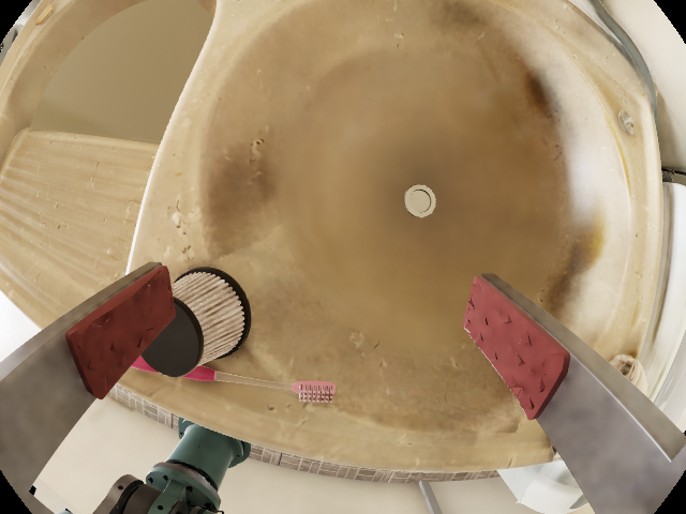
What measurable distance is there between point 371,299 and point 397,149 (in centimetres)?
22.2

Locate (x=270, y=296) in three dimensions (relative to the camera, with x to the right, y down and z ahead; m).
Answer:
(-0.066, 0.036, 0.248)

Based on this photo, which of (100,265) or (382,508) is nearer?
(100,265)

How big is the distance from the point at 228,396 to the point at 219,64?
276 mm

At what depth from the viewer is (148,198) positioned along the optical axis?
0.596 ft

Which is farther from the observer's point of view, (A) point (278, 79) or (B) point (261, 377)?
(A) point (278, 79)

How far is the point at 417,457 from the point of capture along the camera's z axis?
7.54 inches

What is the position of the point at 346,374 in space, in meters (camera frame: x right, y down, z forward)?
(0.004, 0.111, 0.247)

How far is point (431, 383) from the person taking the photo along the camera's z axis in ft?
0.89

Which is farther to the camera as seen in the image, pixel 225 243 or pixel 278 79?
pixel 278 79

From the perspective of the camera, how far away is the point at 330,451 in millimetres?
186

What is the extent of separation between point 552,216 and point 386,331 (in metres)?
0.29

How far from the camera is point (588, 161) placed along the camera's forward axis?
0.858 feet

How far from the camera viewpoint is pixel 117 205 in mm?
231

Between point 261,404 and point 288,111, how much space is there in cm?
29.6

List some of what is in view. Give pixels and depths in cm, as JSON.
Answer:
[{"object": "pink toothbrush", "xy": [302, 386], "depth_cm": 18.9}]

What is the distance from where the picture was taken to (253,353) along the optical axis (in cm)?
19.0

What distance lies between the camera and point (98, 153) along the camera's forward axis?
240 millimetres
